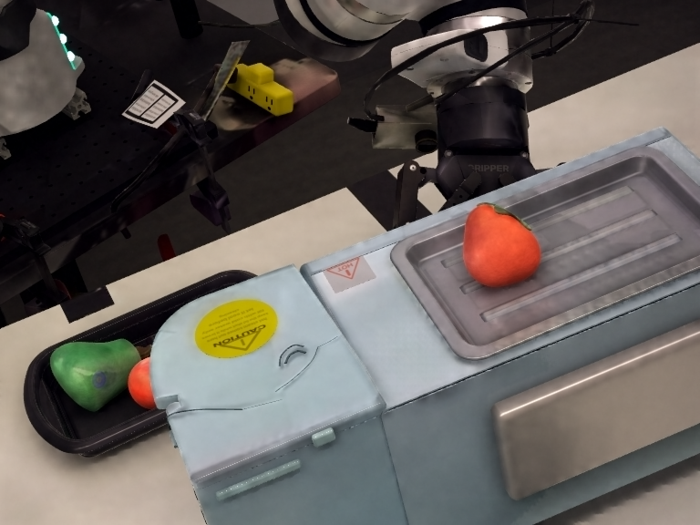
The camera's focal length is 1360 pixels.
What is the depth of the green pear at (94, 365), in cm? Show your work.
True span ≈ 7.5 cm
Edges: (63, 389), (128, 341)
Span in the image = √((128 − 63)² + (389 − 341)²) = 81 px
Depth = focal length × true span / span in the image = 1360 × 7.5 / 81 = 125.9 cm
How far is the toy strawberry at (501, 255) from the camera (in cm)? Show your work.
True span ≈ 5.7 cm
Edges: (501, 207), (501, 285)
Span in the image = 285 − 207 = 78 px
Depth = focal length × true span / span in the image = 1360 × 5.7 / 78 = 99.4 cm
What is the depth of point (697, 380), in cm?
97.5
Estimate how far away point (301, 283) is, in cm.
101.3
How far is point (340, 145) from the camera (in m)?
2.850
